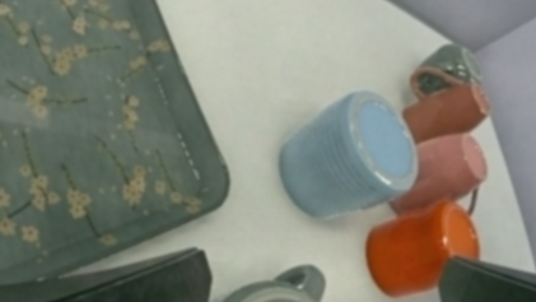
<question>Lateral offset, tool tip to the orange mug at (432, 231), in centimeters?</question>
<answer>right: 10 centimeters</answer>
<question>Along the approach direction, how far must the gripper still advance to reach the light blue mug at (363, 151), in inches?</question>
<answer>approx. 8 inches</answer>
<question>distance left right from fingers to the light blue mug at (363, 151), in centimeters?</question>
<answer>right: 3 centimeters</answer>
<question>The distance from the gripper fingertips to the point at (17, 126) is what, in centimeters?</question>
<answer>approx. 25 centimeters</answer>
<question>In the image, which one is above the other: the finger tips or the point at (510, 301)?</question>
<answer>the finger tips</answer>
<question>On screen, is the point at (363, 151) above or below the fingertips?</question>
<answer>above</answer>
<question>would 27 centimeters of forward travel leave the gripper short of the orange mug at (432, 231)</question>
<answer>no</answer>
